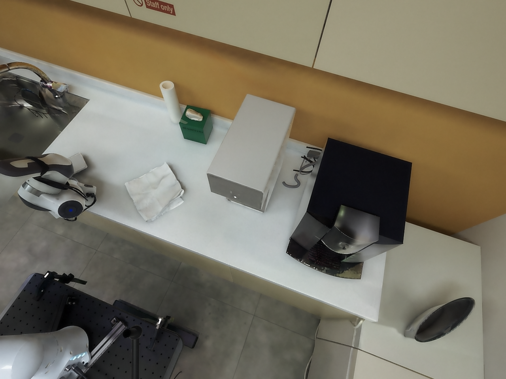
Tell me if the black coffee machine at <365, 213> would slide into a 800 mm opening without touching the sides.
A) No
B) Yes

B) Yes

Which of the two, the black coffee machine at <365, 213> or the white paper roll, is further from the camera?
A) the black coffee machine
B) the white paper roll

B) the white paper roll

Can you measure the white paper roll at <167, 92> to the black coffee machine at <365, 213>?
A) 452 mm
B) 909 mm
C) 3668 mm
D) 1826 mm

B) 909 mm

